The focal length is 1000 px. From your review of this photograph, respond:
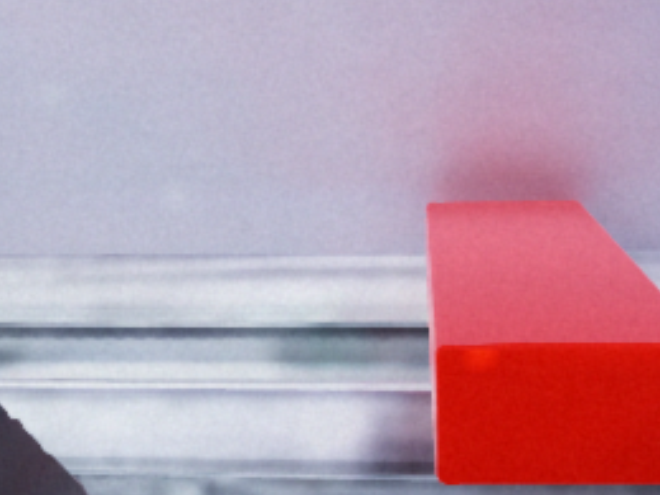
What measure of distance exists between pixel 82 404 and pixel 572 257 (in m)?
0.062

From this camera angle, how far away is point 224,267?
17.5 cm

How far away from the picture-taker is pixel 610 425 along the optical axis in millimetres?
92

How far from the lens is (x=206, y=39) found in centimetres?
14.0

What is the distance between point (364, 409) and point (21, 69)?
0.073m

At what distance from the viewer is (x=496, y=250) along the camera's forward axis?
0.423 feet

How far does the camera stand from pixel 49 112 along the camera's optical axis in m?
0.154

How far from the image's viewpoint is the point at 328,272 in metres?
0.172

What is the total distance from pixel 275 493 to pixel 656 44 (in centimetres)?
7.8

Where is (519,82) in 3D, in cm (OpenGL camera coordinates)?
(2.8, 2.4, -14.3)

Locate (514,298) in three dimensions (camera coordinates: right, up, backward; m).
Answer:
(0.020, -0.005, -0.107)

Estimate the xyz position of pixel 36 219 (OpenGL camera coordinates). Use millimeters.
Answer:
(-51, 5, -176)

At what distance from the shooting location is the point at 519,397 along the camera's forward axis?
0.302 feet

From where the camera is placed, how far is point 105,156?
0.530ft

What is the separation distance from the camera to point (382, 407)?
0.389ft
